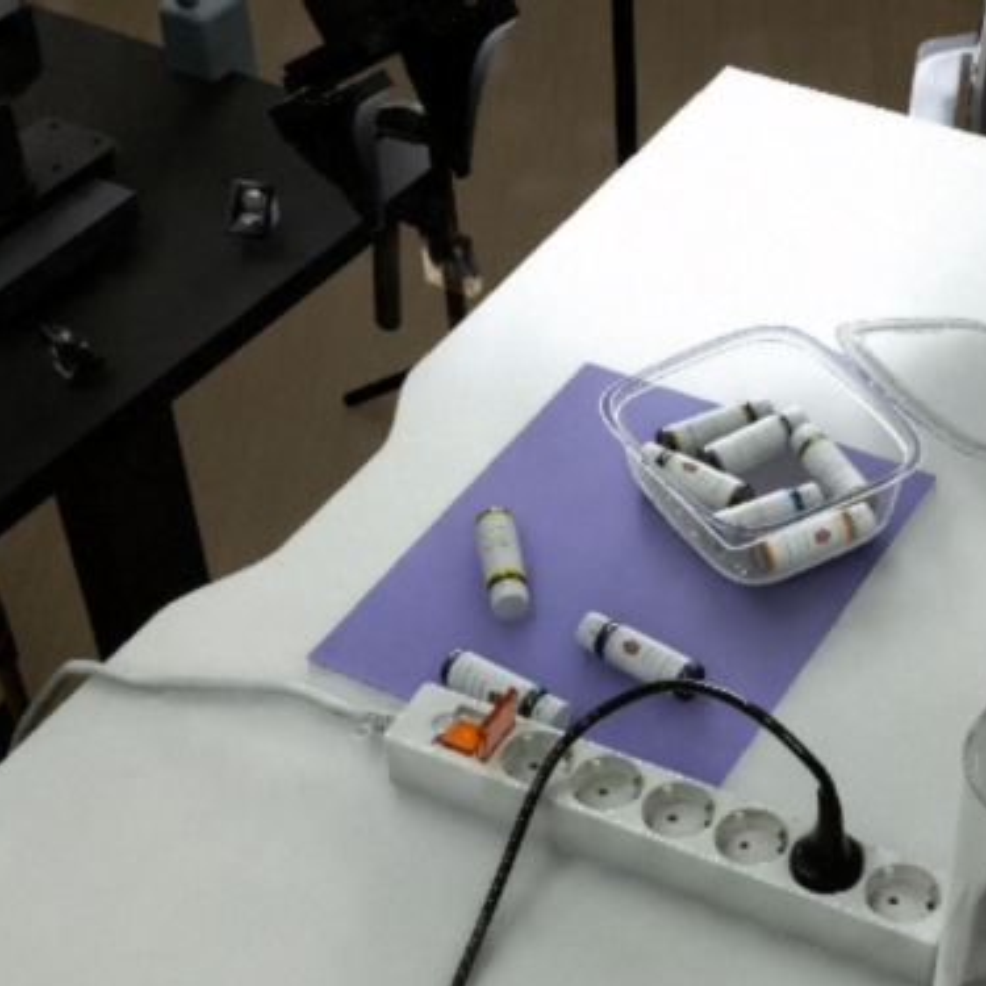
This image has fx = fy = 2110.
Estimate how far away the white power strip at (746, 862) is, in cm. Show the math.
Actual size ≈ 5.8 cm
Opposite edges: (728, 911), (768, 807)
Apparent size = sqrt((768 - 728)^2 + (911 - 807)^2) = 111 px
Depth = focal length * actual size / apparent size = 2110 * 5.8 / 111 = 110.3 cm
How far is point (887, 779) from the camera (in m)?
1.169
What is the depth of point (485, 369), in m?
1.433
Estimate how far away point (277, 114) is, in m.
1.157
